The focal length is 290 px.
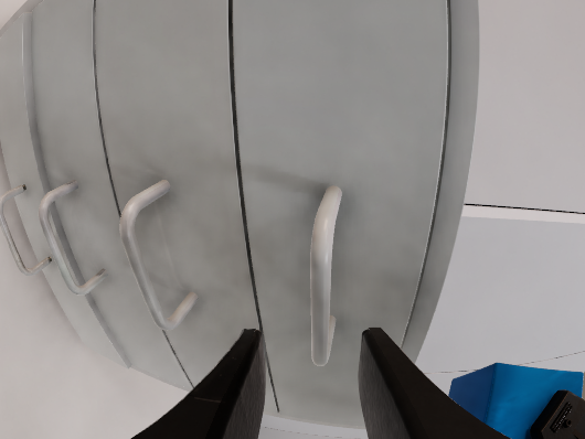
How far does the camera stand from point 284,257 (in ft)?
0.388

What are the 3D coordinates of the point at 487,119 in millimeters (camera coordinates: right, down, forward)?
(267, -138, 312)

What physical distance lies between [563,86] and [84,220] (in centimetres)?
58.0

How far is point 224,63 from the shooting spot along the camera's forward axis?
0.089 meters

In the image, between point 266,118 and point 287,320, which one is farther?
point 287,320

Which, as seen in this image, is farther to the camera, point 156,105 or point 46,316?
point 46,316

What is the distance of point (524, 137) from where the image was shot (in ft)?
1.000

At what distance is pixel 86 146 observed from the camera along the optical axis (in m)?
0.122

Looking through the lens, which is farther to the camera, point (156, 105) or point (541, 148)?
point (541, 148)

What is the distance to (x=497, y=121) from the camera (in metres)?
0.309

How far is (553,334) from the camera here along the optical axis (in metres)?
0.420

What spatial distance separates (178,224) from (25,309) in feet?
0.776

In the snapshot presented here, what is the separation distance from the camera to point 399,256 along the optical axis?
10.5cm

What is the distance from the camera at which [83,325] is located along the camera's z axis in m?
0.212

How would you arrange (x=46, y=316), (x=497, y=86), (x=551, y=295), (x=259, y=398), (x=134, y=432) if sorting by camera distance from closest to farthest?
(x=259, y=398)
(x=46, y=316)
(x=497, y=86)
(x=134, y=432)
(x=551, y=295)

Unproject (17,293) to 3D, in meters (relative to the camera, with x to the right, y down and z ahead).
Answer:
(-0.266, 0.072, 0.177)

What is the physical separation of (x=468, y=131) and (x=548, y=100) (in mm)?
393

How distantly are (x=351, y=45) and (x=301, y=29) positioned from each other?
1.7cm

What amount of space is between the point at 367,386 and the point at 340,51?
0.099 meters

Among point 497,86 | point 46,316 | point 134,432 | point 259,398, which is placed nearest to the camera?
point 259,398

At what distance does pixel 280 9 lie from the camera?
0.076m

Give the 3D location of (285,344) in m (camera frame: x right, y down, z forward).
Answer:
(-0.004, 0.068, 0.144)

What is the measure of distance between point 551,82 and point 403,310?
0.432m
